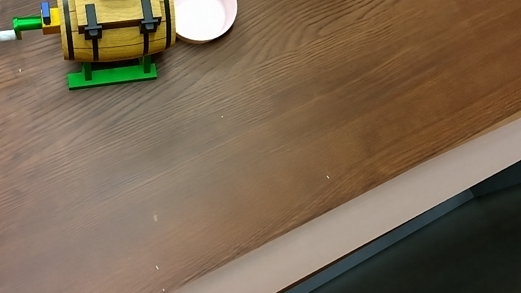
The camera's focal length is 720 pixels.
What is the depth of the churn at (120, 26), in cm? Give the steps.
Actual size ≈ 15.2 cm
Edge pixels: (60, 34), (175, 19)
Apparent size = √((175 - 60)² + (34 - 19)²) = 116 px
Depth = focal length · actual size / apparent size = 720 · 15.2 / 116 = 94.3 cm
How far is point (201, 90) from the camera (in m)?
1.113
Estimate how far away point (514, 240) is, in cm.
105.7
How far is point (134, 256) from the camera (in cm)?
101.3
